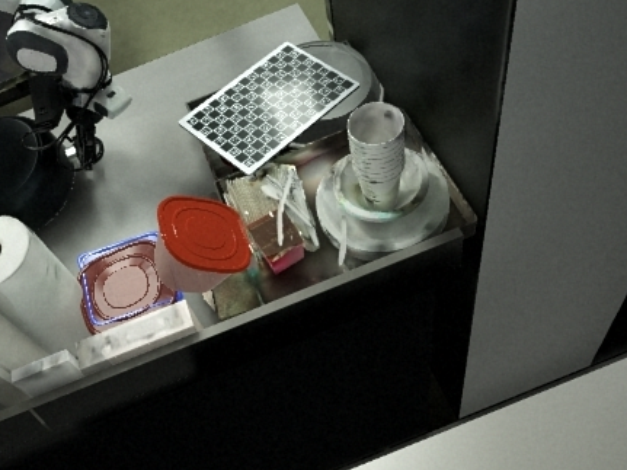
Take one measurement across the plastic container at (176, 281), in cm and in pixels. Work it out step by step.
Real size: about 11.6 cm
Edge pixels: (154, 251), (212, 289)
Size in pixels = sqrt((212 - 154)^2 + (289 - 251)^2) = 69 px
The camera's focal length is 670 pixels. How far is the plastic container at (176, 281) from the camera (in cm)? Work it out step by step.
Depth = focal length * real size / size in pixels = 670 * 11.6 / 69 = 112.6 cm
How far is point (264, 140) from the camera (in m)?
1.233
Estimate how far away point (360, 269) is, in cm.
106.2
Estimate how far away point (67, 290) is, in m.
1.102
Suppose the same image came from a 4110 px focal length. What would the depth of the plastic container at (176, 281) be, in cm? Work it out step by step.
Depth = focal length * real size / size in pixels = 4110 * 11.6 / 69 = 691.0 cm
